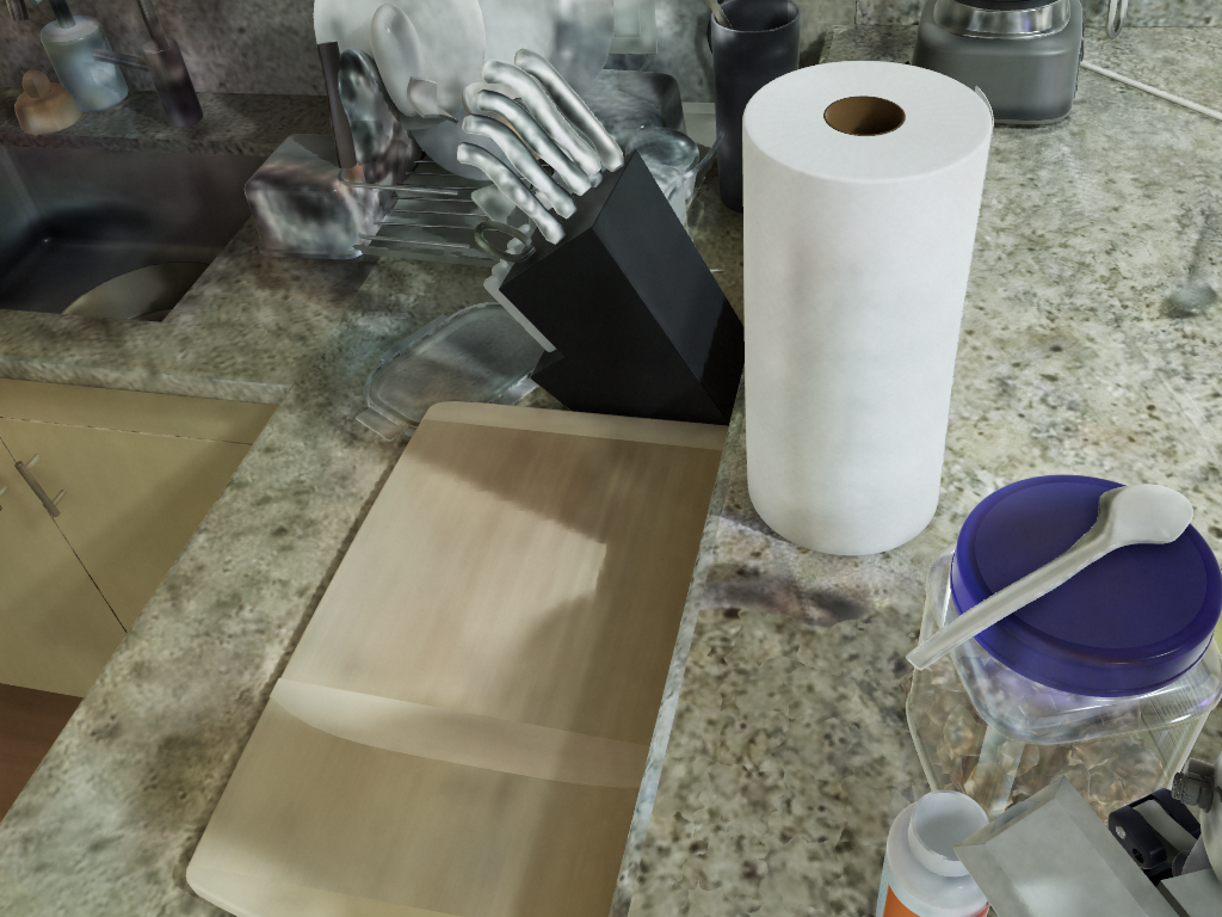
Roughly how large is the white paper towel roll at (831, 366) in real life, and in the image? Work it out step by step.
Actual span: about 30.5 cm
Endpoints: (805, 547), (877, 60)
Span in the image = sqrt((877 - 805)^2 + (547 - 60)^2) = 492 px
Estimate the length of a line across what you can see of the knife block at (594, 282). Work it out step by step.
Actual span: about 32.4 cm
Endpoints: (479, 91), (678, 421)
Span in the image = sqrt((678 - 479)^2 + (421 - 91)^2) = 385 px
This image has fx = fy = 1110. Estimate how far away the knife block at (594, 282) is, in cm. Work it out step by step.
Distance from the camera = focal length * actual span / span in the image = 1110 * 32.4 / 385 = 93.4 cm
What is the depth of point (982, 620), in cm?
47.7
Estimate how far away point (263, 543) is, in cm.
95.1
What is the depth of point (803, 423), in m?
0.67
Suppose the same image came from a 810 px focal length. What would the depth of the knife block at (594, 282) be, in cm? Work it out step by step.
Distance from the camera = focal length * actual span / span in the image = 810 * 32.4 / 385 = 68.2 cm
